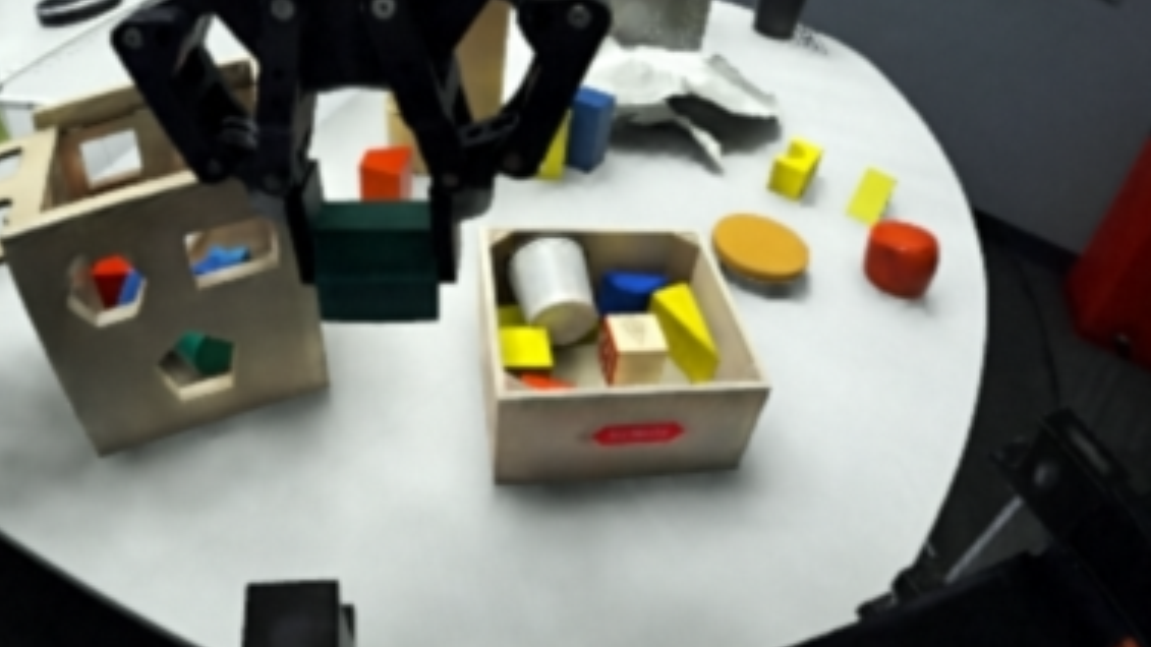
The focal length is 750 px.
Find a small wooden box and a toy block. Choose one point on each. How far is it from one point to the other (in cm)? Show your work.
Small wooden box: pixel (633, 431), depth ≈ 35.4 cm
Toy block: pixel (627, 343), depth ≈ 39.8 cm
Offset in the image plane ≈ 4.6 cm
Depth offset = 39.8 - 35.4 = 4.4 cm
Distance = sqrt(offset in the image plane^2 + depth offset^2) = sqrt(4.6^2 + 4.4^2) = 6.4 cm
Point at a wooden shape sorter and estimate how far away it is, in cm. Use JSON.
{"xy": [141, 404], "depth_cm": 32.6}
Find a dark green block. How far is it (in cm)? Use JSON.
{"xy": [370, 279], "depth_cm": 22.3}
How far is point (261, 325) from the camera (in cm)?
33.6
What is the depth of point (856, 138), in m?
0.724
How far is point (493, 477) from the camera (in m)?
0.365
